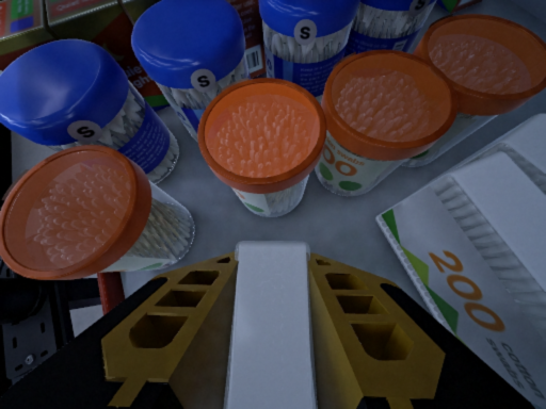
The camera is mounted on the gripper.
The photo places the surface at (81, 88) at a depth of 109 mm.
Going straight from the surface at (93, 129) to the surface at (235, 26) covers 103 mm.
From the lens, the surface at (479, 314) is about 101 mm away.
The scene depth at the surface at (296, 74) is 161 mm.
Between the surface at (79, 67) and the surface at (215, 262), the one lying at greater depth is the surface at (79, 67).
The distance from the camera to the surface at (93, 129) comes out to 116 mm.
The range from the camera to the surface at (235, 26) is 121 mm.
